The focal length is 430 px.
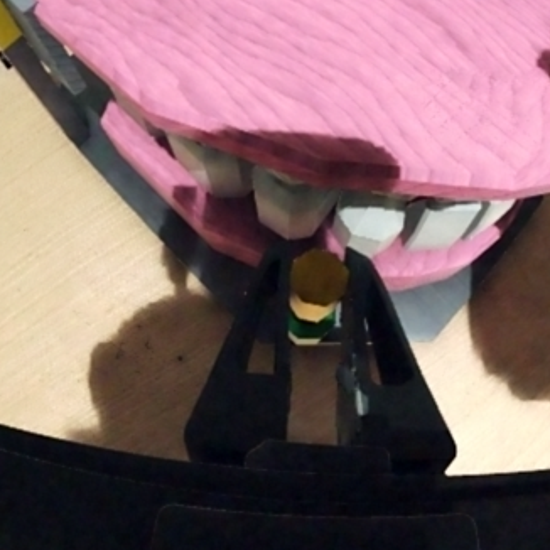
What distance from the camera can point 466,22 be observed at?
0.300 ft

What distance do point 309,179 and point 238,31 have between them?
42mm

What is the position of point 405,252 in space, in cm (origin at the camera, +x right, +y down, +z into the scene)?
(4.8, -0.9, 15.3)

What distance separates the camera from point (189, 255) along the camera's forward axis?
0.183 m

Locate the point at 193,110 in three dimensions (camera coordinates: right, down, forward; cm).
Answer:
(-1.7, -3.5, 8.5)

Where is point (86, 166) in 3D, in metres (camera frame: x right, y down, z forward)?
(-0.098, -0.057, 0.204)

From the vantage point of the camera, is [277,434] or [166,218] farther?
[166,218]

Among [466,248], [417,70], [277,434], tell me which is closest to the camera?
[277,434]

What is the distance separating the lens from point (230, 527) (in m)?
0.037

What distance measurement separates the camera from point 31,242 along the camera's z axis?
194mm

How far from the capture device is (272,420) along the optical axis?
0.218ft

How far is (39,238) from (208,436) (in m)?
0.176

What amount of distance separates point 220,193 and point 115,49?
0.073 metres

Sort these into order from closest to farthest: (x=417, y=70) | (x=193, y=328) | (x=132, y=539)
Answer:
(x=132, y=539) < (x=417, y=70) < (x=193, y=328)

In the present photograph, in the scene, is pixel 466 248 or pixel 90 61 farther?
pixel 466 248

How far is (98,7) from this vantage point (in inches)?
3.79

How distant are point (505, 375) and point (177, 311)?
152 millimetres

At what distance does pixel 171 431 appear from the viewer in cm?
17.1

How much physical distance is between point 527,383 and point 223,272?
150mm

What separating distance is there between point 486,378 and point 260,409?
14.6 cm

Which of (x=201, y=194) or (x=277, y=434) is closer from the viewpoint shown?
(x=277, y=434)

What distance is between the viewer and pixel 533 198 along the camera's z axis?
18.9 centimetres

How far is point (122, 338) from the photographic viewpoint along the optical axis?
181 millimetres
